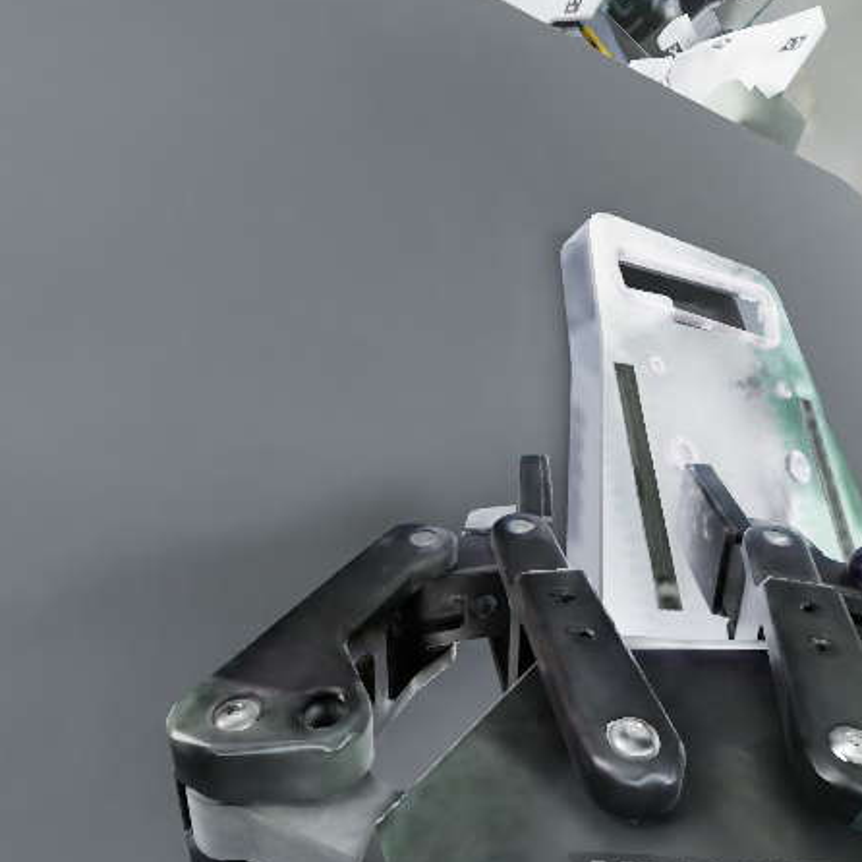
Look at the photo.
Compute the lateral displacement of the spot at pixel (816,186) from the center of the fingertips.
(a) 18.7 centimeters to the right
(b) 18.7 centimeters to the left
a
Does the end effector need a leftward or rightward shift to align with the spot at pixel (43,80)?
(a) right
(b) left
b
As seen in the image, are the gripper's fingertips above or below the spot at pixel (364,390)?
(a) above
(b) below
b
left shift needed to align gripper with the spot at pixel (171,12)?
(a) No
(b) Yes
b
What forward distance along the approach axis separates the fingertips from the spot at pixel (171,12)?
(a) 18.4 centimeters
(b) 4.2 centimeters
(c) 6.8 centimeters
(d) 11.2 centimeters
d
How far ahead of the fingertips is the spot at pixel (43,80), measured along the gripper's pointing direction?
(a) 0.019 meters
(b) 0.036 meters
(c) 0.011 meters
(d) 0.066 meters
d
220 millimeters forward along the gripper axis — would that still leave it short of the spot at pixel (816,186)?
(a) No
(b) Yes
b
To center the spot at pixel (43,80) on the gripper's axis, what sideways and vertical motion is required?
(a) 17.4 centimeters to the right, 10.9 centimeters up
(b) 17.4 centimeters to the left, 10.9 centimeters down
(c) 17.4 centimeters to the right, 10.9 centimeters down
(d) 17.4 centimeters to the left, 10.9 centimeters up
d
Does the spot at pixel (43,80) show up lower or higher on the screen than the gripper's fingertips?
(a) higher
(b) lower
a
